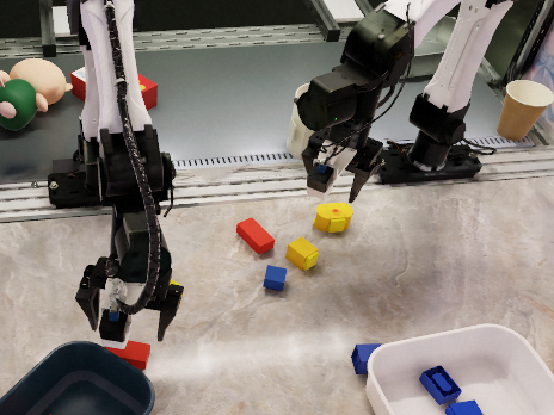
The distance between the lens and point 282,214 is 126 cm.
The distance between the lens and the dark blue container at 92,382 is 93 cm.
The distance between the lens and the white container at 511,397 is 103 cm.
The distance between the lens and the paper cup at 524,100 is 153 cm.
The distance between the lens and the plush toy at 39,85 is 133 cm.
The distance between the lens and point 1,209 is 117 cm.
Point 457,298 has a depth from the camera of 117 cm.
The z-distance from the camera to point 195,81 is 153 cm.
